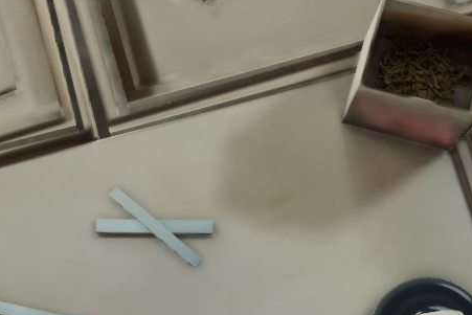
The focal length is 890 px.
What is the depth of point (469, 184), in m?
0.933
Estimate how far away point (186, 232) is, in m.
0.929
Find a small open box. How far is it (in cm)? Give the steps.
Position in the image: (365, 106)
Opposite edges: (406, 140), (441, 8)
Size in the image = sqrt((441 - 406)^2 + (140 - 8)^2) = 137 px
Physical size ≈ 13.7 cm
Depth = focal length * physical size / size in the image = 890 * 13.7 / 137 = 89.0 cm
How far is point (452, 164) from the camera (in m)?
0.932
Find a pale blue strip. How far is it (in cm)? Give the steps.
Position in the image: (160, 234)
Opposite edges: (112, 190), (198, 264)
Size in the image = sqrt((198 - 112)^2 + (264 - 190)^2) = 113 px
Physical size ≈ 12.0 cm
Depth = focal length * physical size / size in the image = 890 * 12.0 / 113 = 94.5 cm
